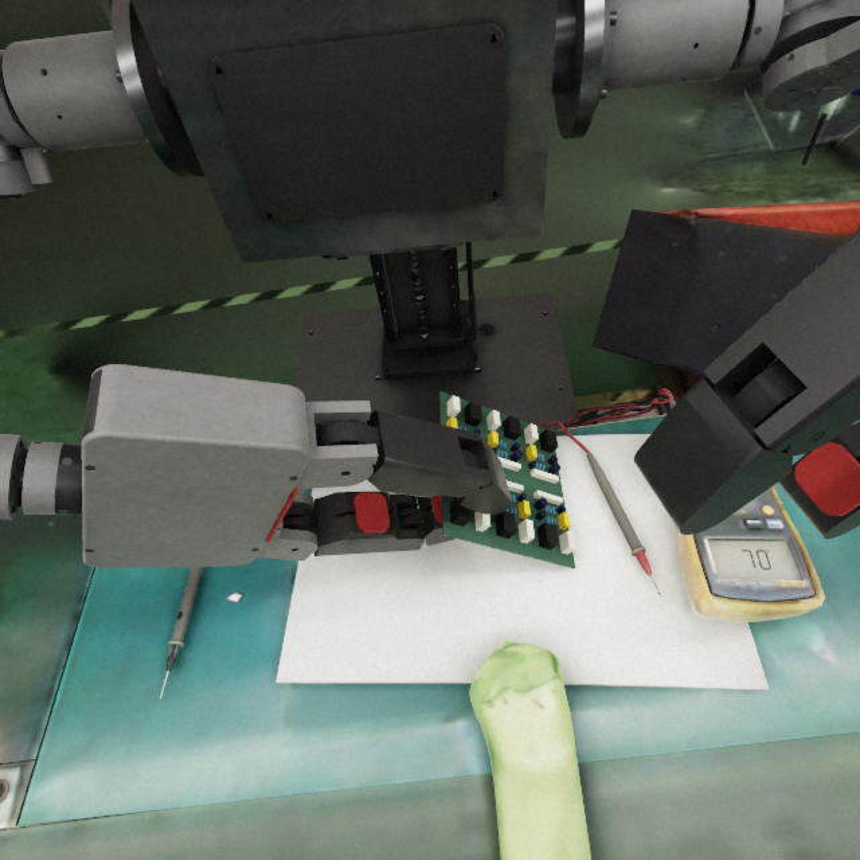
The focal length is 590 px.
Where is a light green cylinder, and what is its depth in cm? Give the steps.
Location: (542, 816)
Edge pixels: (490, 761), (575, 745)
Size in pixels = sqrt((575 - 490)**2 + (761 - 745)**2) = 86 px
Real size ~ 5.7 cm
Depth = focal length * real size / size in pixels = 590 * 5.7 / 86 = 39.1 cm
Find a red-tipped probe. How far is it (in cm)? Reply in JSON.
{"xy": [633, 544], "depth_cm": 49.5}
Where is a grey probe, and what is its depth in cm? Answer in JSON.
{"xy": [183, 613], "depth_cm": 50.1}
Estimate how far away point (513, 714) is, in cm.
40.1
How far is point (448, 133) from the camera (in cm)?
51.4
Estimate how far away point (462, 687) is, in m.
0.45
